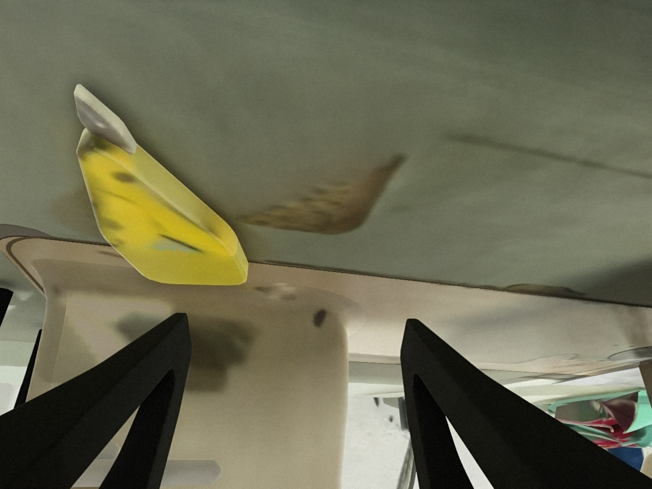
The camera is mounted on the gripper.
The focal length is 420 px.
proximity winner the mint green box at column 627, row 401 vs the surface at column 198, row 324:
The surface at column 198, row 324
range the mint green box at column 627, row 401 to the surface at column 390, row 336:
16 in
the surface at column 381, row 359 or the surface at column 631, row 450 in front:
The surface at column 381, row 359
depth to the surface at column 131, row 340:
7 in
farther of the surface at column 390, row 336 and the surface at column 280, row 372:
The surface at column 390, row 336
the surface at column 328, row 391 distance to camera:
8 in
